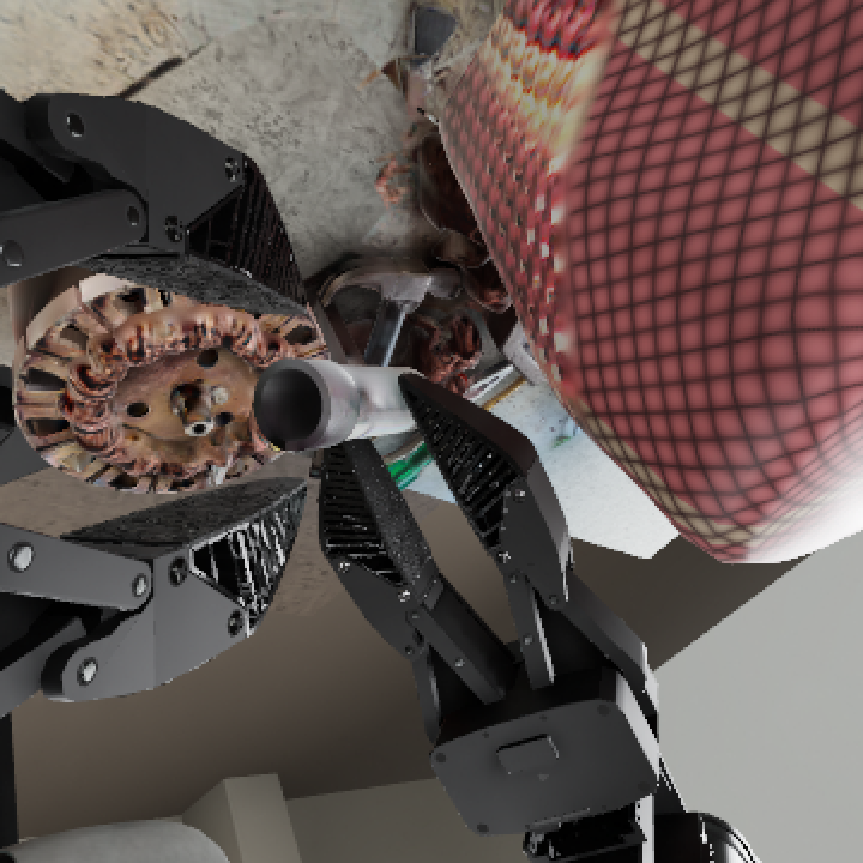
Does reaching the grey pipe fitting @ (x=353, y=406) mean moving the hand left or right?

Right.

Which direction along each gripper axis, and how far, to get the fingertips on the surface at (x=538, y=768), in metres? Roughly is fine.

0.06 m right / 0.14 m down / 0.06 m forward.

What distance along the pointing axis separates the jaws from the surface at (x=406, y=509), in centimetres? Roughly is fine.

7 cm.

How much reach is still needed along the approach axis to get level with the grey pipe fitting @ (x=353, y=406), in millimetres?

15 mm.

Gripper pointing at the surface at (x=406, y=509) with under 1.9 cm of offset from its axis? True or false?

False.

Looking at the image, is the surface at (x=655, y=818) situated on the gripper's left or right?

Right.

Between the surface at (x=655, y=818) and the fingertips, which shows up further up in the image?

The fingertips.

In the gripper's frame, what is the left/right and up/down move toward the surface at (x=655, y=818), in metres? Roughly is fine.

0.11 m right / 0.20 m down.

